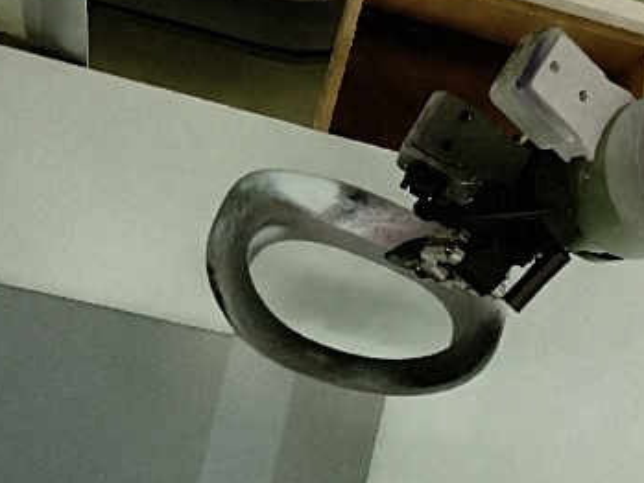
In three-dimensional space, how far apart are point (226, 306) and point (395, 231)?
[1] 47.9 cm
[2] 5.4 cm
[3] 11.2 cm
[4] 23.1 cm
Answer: 3
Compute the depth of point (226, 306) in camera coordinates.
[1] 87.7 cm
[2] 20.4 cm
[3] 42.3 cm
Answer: 1
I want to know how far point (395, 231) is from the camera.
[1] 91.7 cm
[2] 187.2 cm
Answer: 1
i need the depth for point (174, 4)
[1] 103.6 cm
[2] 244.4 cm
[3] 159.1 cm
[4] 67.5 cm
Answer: 3
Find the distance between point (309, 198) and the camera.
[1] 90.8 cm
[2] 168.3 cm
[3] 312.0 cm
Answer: 1
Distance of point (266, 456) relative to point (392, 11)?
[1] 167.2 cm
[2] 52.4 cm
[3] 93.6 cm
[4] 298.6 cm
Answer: 2
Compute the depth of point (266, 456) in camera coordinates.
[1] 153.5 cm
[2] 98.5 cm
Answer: 2
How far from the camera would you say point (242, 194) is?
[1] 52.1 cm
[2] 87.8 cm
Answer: 2
